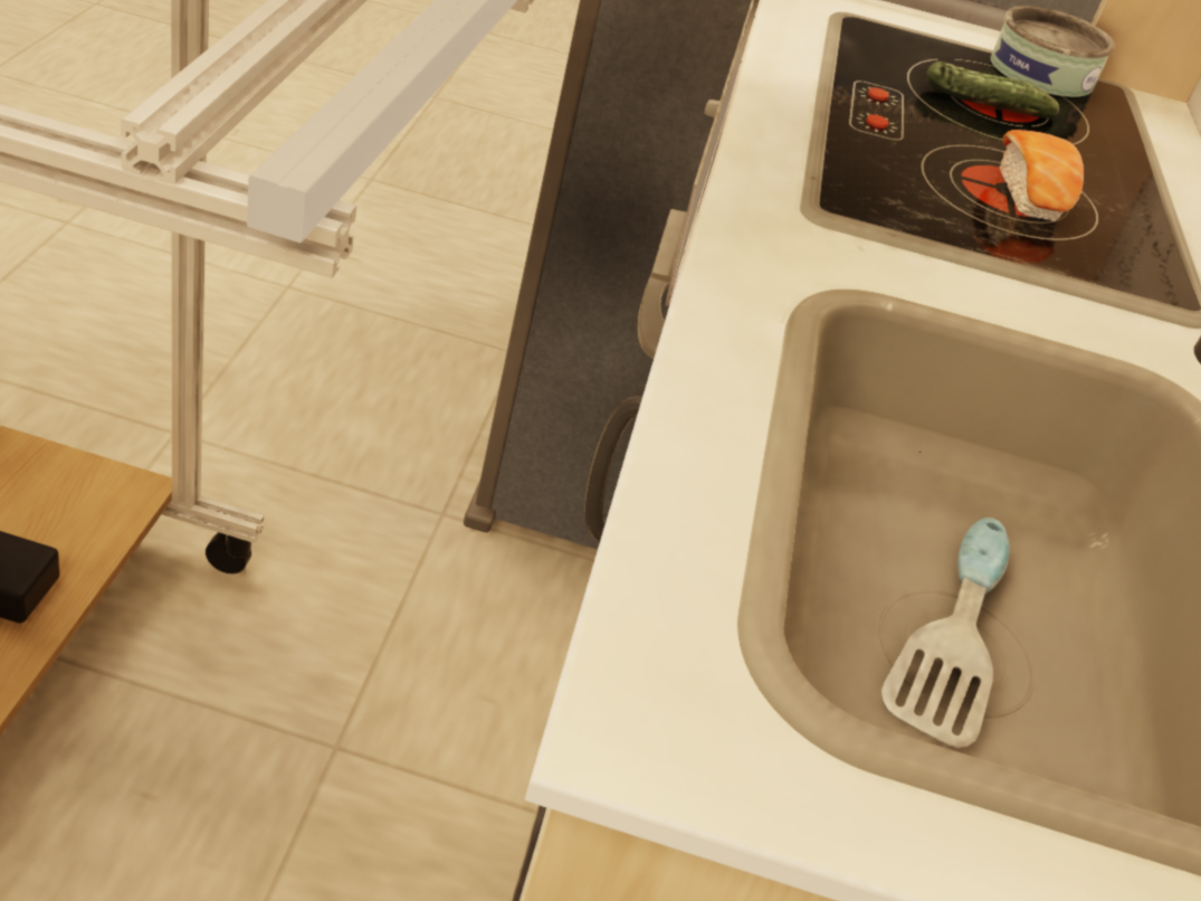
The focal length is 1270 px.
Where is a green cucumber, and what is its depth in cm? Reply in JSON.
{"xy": [989, 92], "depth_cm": 72.1}
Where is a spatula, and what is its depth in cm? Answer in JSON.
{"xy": [987, 552], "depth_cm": 51.5}
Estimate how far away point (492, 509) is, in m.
1.342
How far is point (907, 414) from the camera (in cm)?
56.6
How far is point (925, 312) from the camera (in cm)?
53.8
